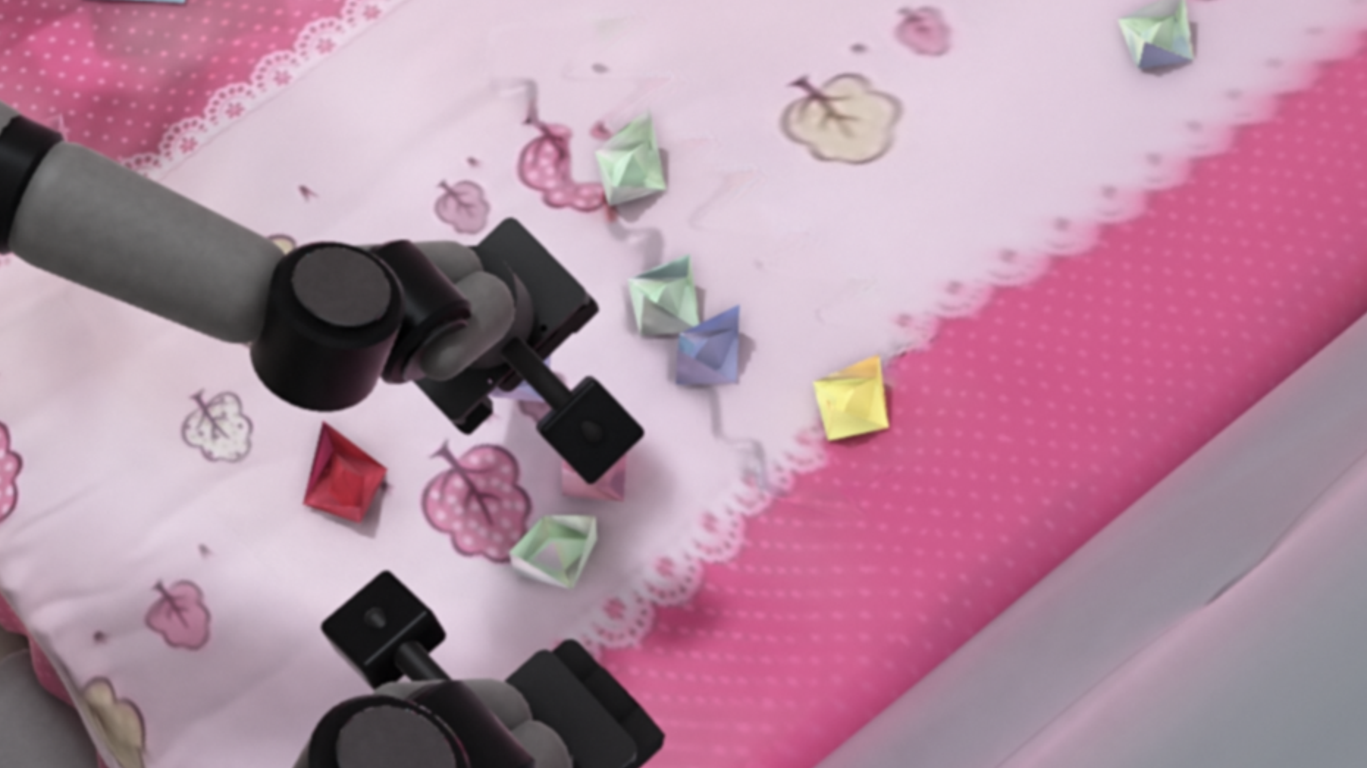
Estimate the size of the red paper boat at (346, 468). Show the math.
Real size ≈ 4.4 cm
Edge pixels: (332, 513), (355, 444)
Size in the image = sqrt((355 - 332)^2 + (513 - 444)^2) = 73 px
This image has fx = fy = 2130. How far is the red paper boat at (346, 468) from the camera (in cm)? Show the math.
Depth = focal length * real size / size in the image = 2130 * 4.4 / 73 = 128.4 cm
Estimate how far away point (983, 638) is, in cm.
115.1
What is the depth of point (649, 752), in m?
0.98
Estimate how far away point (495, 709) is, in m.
0.89
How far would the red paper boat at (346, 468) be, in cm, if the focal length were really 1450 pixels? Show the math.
Depth = focal length * real size / size in the image = 1450 * 4.4 / 73 = 87.4 cm
